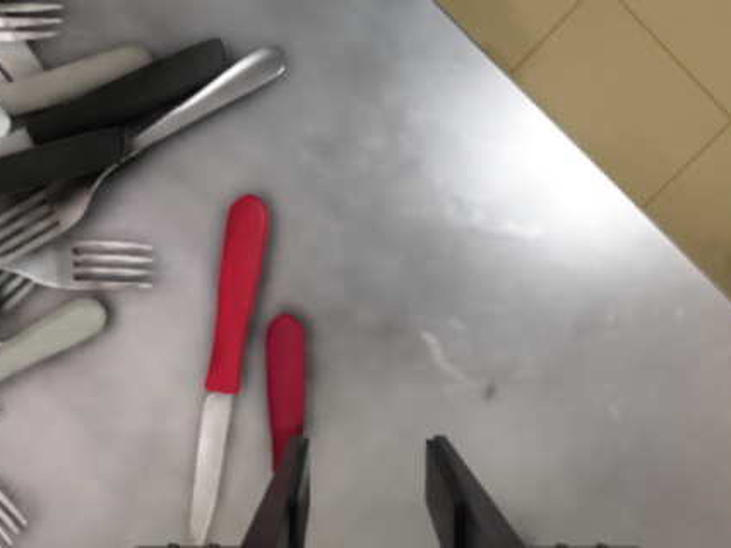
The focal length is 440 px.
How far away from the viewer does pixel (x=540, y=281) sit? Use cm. Maybe 22.8 cm.
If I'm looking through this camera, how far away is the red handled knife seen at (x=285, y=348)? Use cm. 21.7 cm, roughly.
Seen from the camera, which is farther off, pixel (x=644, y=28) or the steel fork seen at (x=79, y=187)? Probably pixel (x=644, y=28).
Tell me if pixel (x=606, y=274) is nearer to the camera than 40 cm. yep
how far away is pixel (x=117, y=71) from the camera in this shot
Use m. Close to 0.203 m.
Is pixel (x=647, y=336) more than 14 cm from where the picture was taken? yep
